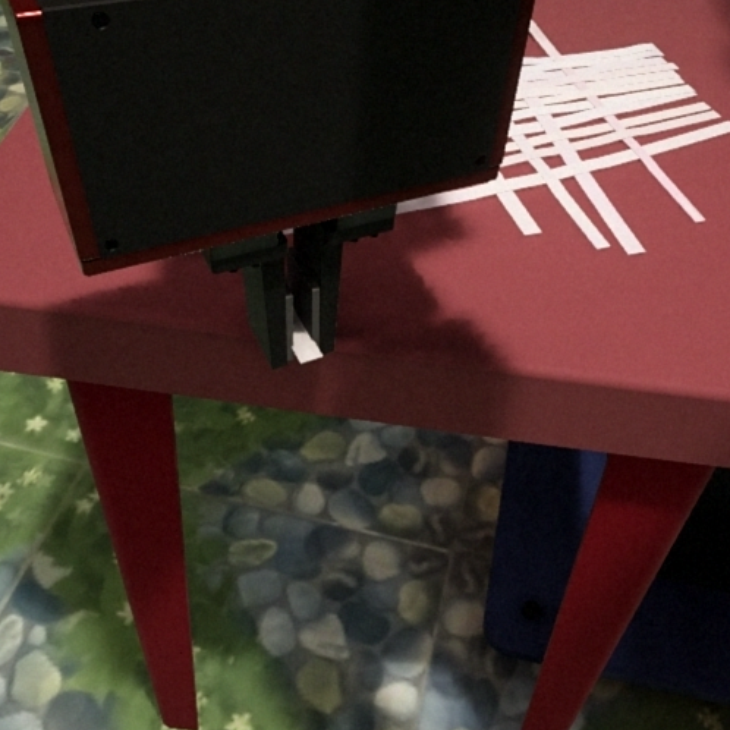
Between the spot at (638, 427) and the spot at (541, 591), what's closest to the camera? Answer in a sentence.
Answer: Of the two, the spot at (638, 427) and the spot at (541, 591), the one nearest the camera is the spot at (638, 427).
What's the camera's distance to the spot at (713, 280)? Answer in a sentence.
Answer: The range from the camera to the spot at (713, 280) is 0.409m.
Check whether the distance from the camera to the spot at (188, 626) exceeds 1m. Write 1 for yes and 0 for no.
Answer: 0
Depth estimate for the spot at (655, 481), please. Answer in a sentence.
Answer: The z-distance from the camera to the spot at (655, 481) is 0.424m.
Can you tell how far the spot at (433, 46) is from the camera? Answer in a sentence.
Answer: The estimated depth of the spot at (433, 46) from the camera is 0.259m.
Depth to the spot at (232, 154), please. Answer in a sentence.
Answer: Looking through the camera, the spot at (232, 154) is about 0.256m away.
